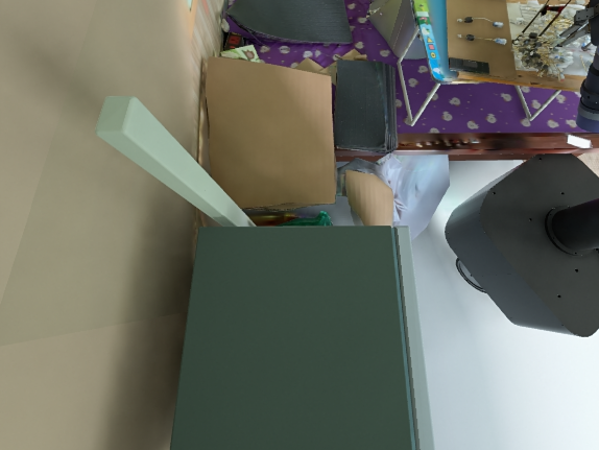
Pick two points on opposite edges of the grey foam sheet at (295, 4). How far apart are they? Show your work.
Physical size: about 46.9 cm
Endpoints: (234, 2), (345, 6)
Size in pixels = sqrt((345 - 234)^2 + (6 - 2)^2) = 111 px
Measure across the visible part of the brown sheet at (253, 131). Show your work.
Physical size: about 40.5 cm
Endpoints: (209, 133), (332, 128)
Size in pixels = sqrt((332 - 209)^2 + (133 - 128)^2) = 123 px
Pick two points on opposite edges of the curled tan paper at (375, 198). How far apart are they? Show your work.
Physical size: about 16.2 cm
Endpoints: (347, 198), (393, 198)
Size in pixels = 393 - 347 = 46 px
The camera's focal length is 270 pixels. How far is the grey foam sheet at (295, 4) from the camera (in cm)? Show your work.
Depth = focal length * physical size / size in pixels = 270 * 46.9 / 111 = 114.1 cm
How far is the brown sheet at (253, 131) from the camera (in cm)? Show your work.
Depth = focal length * physical size / size in pixels = 270 * 40.5 / 123 = 88.9 cm
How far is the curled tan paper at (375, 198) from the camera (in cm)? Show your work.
Depth = focal length * physical size / size in pixels = 270 * 16.2 / 46 = 95.1 cm
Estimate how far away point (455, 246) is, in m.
1.221
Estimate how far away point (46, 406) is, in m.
0.355
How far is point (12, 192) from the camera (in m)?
0.318
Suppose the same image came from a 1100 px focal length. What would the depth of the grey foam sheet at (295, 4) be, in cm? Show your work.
Depth = focal length * physical size / size in pixels = 1100 * 46.9 / 111 = 464.8 cm
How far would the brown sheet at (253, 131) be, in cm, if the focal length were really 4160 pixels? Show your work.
Depth = focal length * physical size / size in pixels = 4160 * 40.5 / 123 = 1369.8 cm
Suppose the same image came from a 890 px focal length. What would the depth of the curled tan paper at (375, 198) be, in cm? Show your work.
Depth = focal length * physical size / size in pixels = 890 * 16.2 / 46 = 313.4 cm
